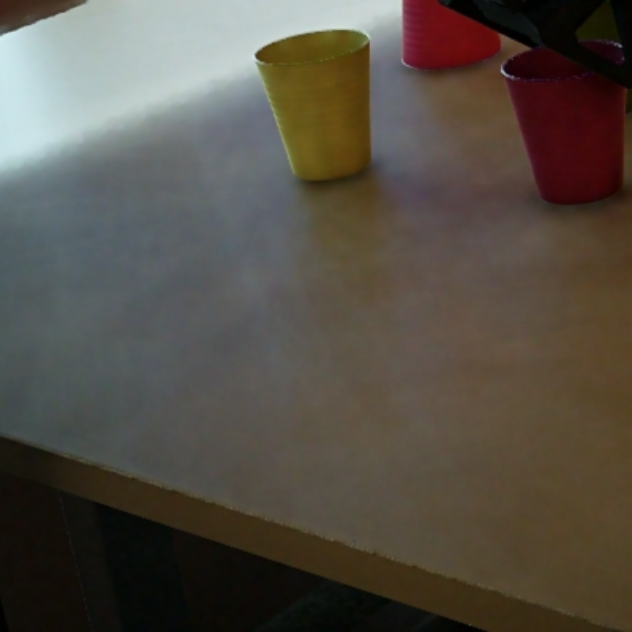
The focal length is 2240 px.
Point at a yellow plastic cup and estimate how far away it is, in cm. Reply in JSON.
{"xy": [299, 95], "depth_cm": 142.0}
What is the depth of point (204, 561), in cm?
229.3
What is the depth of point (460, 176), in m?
1.420
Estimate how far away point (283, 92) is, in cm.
142.3
